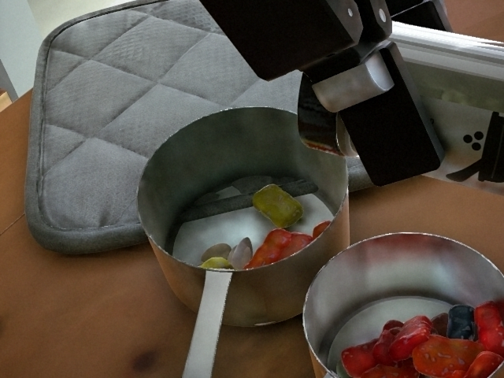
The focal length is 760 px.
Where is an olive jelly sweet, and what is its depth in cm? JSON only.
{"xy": [272, 200], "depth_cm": 33.5}
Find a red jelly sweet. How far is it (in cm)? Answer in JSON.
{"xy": [413, 335], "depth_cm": 26.6}
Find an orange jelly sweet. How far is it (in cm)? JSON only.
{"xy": [439, 352], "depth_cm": 26.3}
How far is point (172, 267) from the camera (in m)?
0.288
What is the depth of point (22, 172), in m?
0.404
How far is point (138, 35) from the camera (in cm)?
45.9
